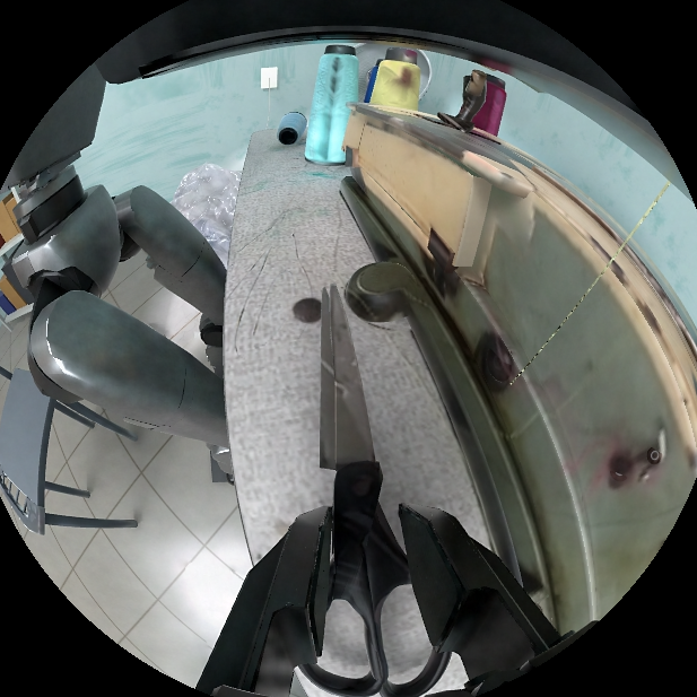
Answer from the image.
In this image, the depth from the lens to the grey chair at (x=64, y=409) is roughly 0.482 m.
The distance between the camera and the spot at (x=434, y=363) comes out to 0.122 m.
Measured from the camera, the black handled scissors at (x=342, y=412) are 0.092 m away.
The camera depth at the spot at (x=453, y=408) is 0.110 m.
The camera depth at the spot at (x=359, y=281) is 0.142 m.
